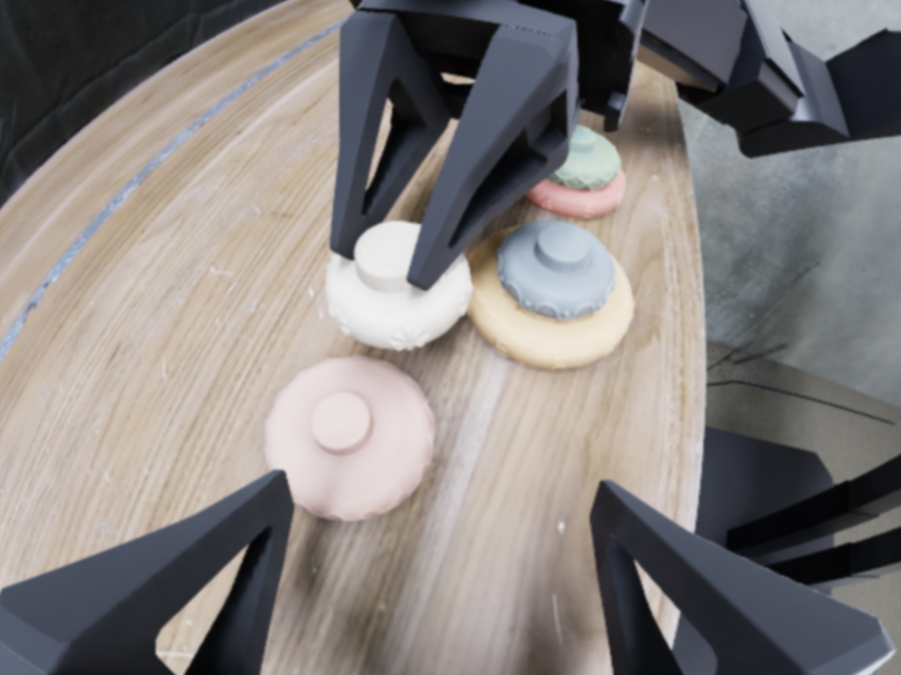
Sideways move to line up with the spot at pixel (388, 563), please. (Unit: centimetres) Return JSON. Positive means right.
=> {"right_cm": -2.5}
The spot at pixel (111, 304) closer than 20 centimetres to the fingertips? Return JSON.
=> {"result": false}
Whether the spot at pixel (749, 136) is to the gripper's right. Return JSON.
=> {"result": true}
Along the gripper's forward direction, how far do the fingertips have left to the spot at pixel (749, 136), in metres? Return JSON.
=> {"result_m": 0.265}
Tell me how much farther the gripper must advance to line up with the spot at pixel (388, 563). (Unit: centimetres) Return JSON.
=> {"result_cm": 3.2}
